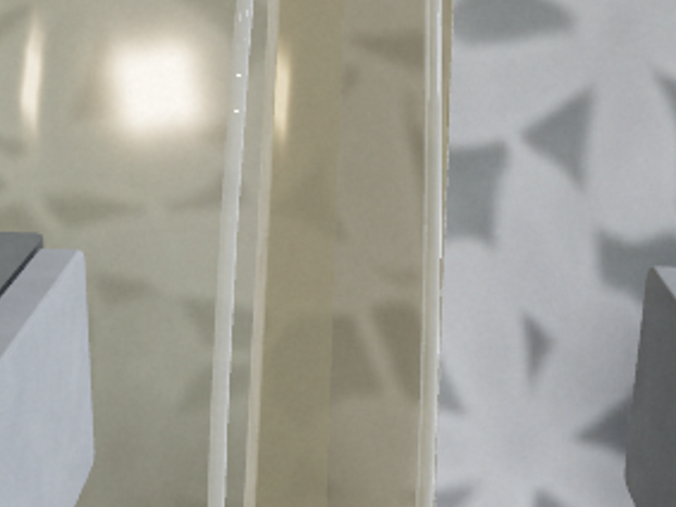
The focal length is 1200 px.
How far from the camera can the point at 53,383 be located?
0.257ft

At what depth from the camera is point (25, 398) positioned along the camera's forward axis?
0.07 metres

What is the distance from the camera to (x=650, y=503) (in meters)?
0.08

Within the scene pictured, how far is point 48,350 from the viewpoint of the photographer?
0.252 feet

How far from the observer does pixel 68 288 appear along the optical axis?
0.268ft
